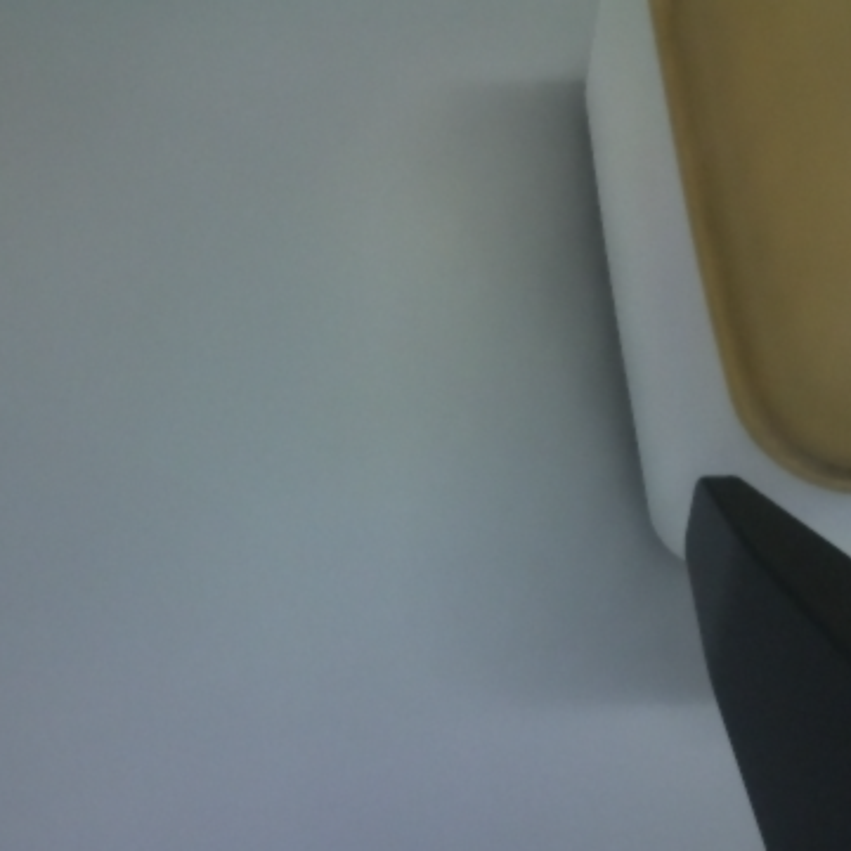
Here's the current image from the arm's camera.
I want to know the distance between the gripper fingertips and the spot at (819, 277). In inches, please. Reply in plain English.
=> 7 in away.
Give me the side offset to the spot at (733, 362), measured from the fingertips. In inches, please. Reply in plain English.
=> Looks like 4 in to the right.
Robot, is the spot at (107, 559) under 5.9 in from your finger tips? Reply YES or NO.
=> NO
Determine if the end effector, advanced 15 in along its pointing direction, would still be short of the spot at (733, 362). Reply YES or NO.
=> NO
